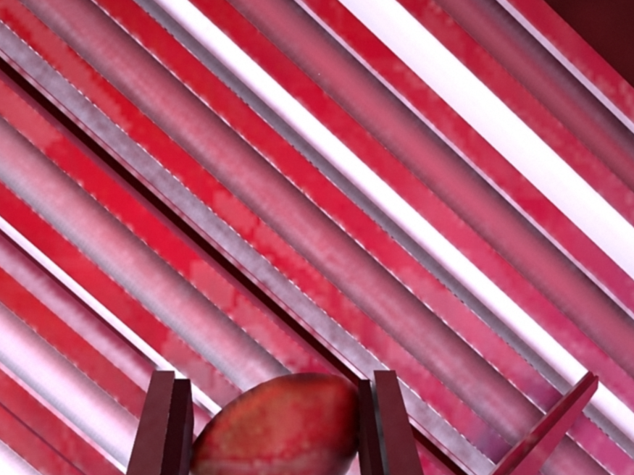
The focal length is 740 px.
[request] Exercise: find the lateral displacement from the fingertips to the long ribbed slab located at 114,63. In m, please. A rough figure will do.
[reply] 0.04 m to the left
